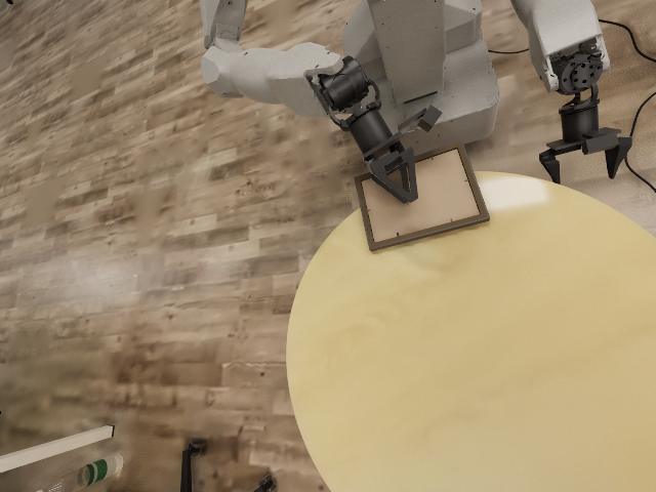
**Question:** distance from camera to the black office chair @ 187,484?
**Answer:** It's roughly 1.23 meters from the lens.

**Question:** How far is the black office chair @ 187,484 away from the clear plastic bottle @ 84,479?
**Answer:** My estimate is 0.56 meters.

**Question:** How far does the clear plastic bottle @ 84,479 lie from the point of view of this shot?
**Answer:** Approximately 1.37 meters.

